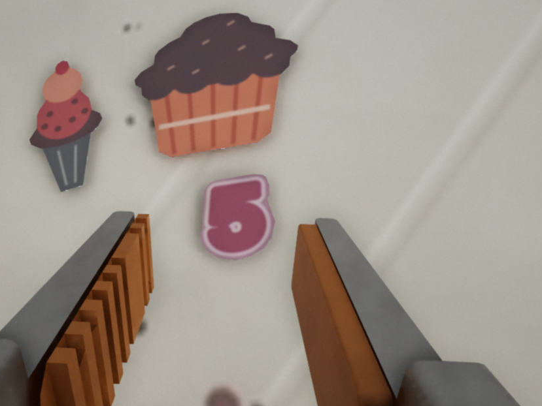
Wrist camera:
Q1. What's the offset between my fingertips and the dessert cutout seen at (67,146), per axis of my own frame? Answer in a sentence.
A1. You'd move 53 millimeters to the left, 7 millimeters up and 56 millimeters forward.

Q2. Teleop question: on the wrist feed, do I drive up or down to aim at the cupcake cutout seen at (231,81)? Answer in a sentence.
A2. That's a move up.

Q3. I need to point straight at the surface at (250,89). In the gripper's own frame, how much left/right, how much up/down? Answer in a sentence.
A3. The sideways and vertical offset from the gripper's axis to the surface at (250,89) is 6 millimeters to the right and 25 millimeters up.

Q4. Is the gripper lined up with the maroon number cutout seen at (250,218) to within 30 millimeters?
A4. yes

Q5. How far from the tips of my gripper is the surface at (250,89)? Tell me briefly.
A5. Looks like 64 millimeters.

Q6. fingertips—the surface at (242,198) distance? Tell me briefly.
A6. Around 38 millimeters to the surface at (242,198).

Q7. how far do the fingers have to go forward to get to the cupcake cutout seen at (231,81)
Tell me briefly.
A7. About 62 millimeters, forward only.

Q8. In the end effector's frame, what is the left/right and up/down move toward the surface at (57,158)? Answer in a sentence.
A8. It needs 56 millimeters to the left and 3 millimeters up.

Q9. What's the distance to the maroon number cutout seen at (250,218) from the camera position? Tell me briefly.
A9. Depth: 105 millimeters.

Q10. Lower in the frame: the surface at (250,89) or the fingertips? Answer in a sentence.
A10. The fingertips are lower in the frame.

